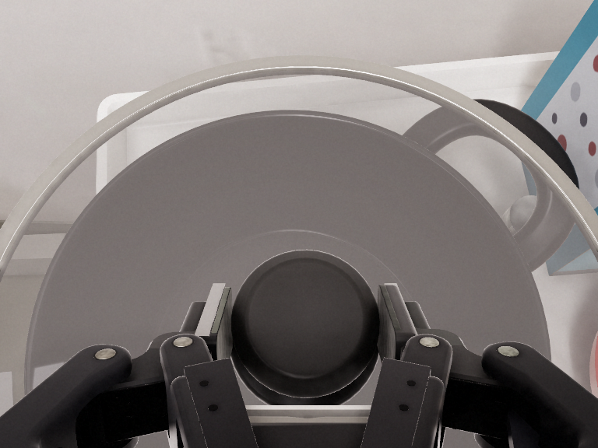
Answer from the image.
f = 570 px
Say which is nearer to the lens: the spot at pixel (x=398, y=386) or the spot at pixel (x=242, y=18). Answer in a sentence.

Looking at the spot at pixel (x=398, y=386) and the spot at pixel (x=242, y=18), the camera sits closer to the spot at pixel (x=398, y=386).

Nearer to camera: the spot at pixel (x=198, y=339), or the spot at pixel (x=143, y=75)? Answer in a sentence.

Of the spot at pixel (x=198, y=339) and the spot at pixel (x=143, y=75), the one in front from the camera's view is the spot at pixel (x=198, y=339).

Between the spot at pixel (x=33, y=403) and the spot at pixel (x=242, y=18), what's the distance, in mm? Answer in a sentence.

The actual distance between the spot at pixel (x=33, y=403) and the spot at pixel (x=242, y=18) is close to 487 mm.

So how far away from us is the spot at pixel (x=388, y=387) in this picture, in mm? Answer in a sentence.

Measured from the camera, the spot at pixel (x=388, y=387) is 121 mm away.

How much distance separates the camera from the spot at pixel (x=54, y=389), in mm? Answer in a sentence.

The spot at pixel (x=54, y=389) is at a depth of 128 mm.

